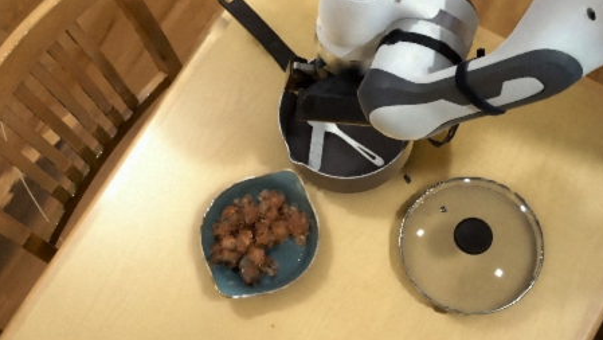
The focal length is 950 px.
Prompt: I want to know how far the spot at pixel (501, 161) is from the camera. In meters, please.
Response: 1.46

Prompt: Looking at this photo, is the bowl @ (296, 262) or the spot at pixel (94, 167) farther from where the picture was taken?
Response: spot at pixel (94, 167)

Prompt: Please compute the straight-line distance between the black pot @ (335, 164) and the glass lid @ (492, 251). In meters, please.
Response: 0.28

Prompt: Could you estimate how far the spot at pixel (574, 114) is from the camera, in meters?
Response: 1.47

Prompt: Find the depth of the black pot @ (335, 164). In meters, please.
Response: 1.48

Prompt: What's the 3D distance the spot at pixel (501, 161) to the bowl @ (296, 262), in meters?
Response: 0.35

Prompt: Work out how far the glass lid @ (492, 251) is from the camera's viewpoint. In meters, please.
Response: 1.37

